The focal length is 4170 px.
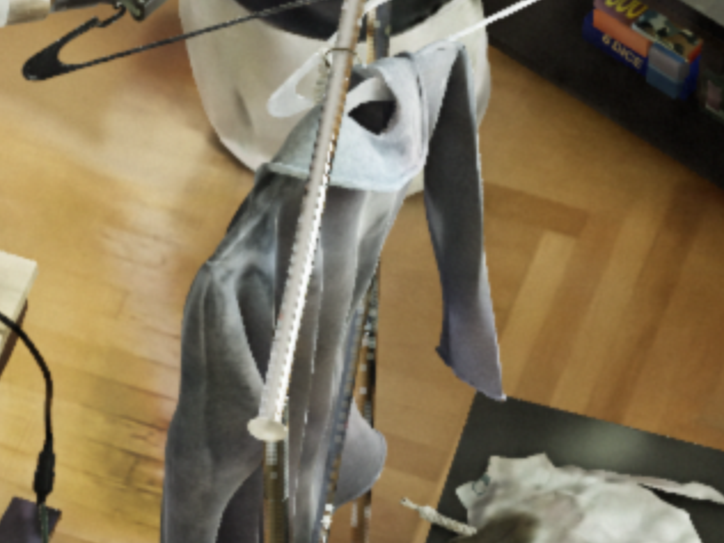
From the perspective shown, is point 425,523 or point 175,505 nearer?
point 175,505

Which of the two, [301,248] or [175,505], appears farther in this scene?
[175,505]

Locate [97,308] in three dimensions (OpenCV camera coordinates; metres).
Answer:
(-0.388, 0.054, 6.106)

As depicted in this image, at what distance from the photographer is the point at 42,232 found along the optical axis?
20.281ft

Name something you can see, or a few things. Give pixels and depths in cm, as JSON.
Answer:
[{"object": "black hanger", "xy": [37, 72], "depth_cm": 450.2}, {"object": "clothes rack", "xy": [273, 507], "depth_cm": 424.4}]

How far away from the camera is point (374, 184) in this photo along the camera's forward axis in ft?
14.31

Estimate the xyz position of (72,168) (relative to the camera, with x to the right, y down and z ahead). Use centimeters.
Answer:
(-43.5, -15.5, 624.8)

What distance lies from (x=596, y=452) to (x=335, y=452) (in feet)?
1.96

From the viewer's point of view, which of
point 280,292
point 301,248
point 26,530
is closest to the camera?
point 301,248

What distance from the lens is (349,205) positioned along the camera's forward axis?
4.49m

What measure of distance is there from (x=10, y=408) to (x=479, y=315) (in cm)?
130.5

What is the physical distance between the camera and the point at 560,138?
6287 millimetres

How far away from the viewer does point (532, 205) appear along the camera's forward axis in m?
6.22

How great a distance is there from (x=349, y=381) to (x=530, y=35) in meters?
1.47

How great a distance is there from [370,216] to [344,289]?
87mm

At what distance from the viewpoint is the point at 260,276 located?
442.0 cm

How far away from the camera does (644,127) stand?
626.7 cm

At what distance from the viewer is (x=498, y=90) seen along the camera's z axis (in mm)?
6337
